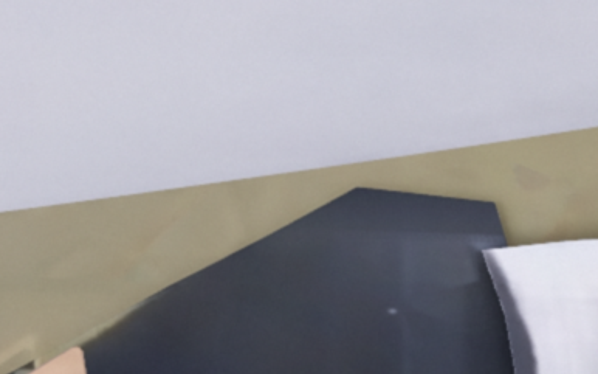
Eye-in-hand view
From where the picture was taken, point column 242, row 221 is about 483 millimeters away.
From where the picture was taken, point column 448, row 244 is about 463 millimeters away.
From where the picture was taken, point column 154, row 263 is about 469 millimeters away.
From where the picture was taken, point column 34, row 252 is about 476 millimeters away.
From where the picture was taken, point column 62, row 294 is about 459 millimeters away.
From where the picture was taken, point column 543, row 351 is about 406 millimeters away.
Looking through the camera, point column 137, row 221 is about 486 millimeters away.
